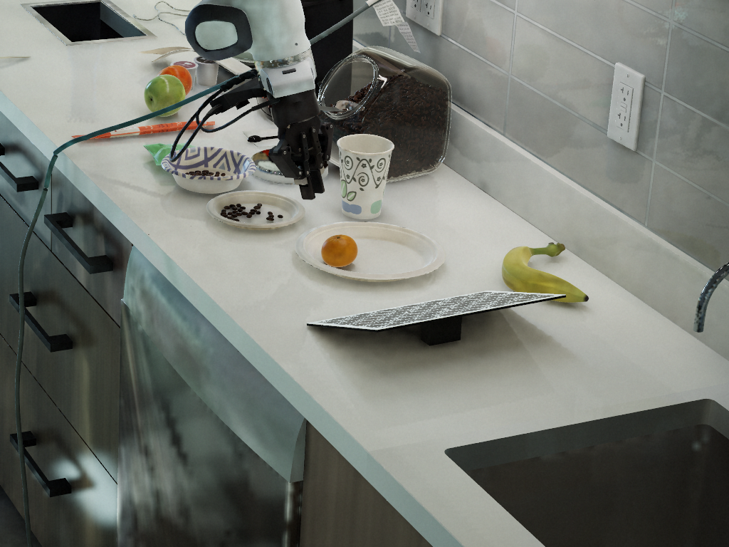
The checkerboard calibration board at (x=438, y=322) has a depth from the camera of 9.2 feet.
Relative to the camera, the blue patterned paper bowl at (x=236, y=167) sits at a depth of 11.0 feet.
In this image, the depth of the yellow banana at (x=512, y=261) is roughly 10.0 feet.
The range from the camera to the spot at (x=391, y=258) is 10.1 feet.
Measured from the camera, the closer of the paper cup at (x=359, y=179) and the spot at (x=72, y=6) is the paper cup at (x=359, y=179).
